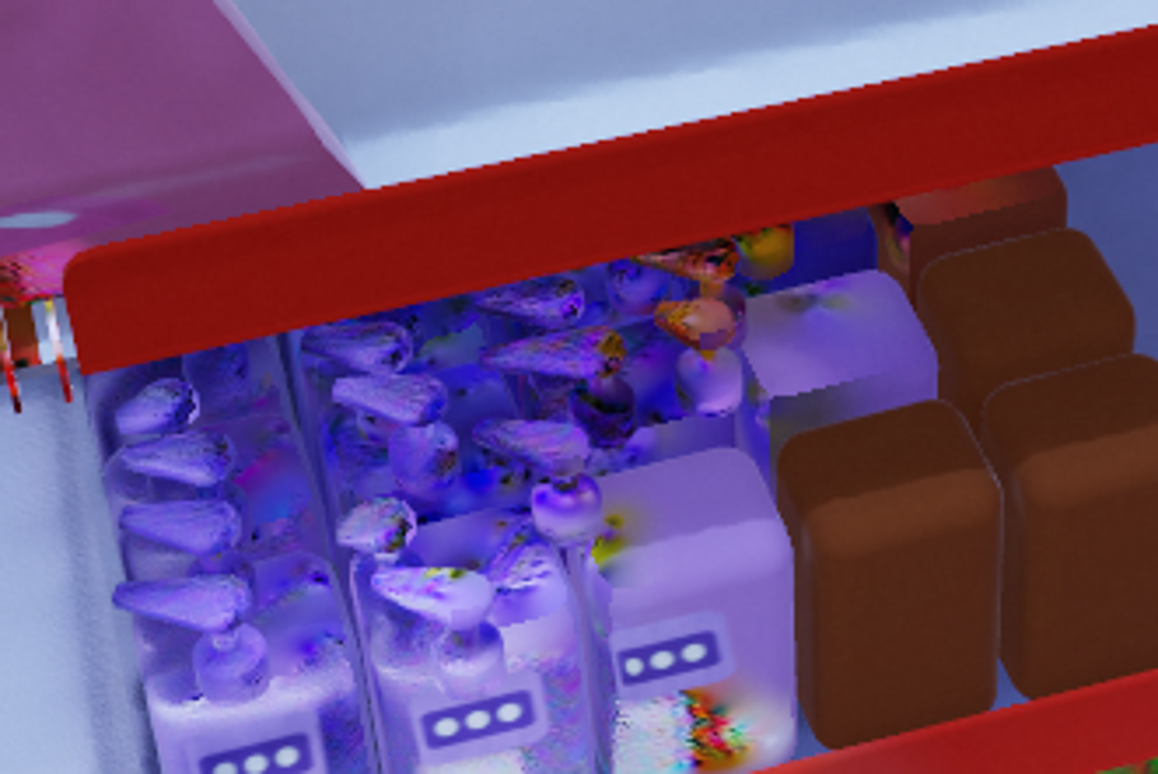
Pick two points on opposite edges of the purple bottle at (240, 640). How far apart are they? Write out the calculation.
Physical size ≈ 7.7 cm
Endpoints: (137, 657), (349, 623)
Apparent size = √((349 - 137)² + (657 - 623)²) = 215 px
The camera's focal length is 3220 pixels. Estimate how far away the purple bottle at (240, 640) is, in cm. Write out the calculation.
Distance = focal length · physical size / apparent size = 3220 · 7.7 / 215 = 115.3 cm
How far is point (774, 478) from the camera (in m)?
1.266
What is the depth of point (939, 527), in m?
1.192
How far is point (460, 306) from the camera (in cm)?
128.3
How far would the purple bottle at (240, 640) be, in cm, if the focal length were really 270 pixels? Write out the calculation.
Distance = focal length · physical size / apparent size = 270 · 7.7 / 215 = 9.7 cm
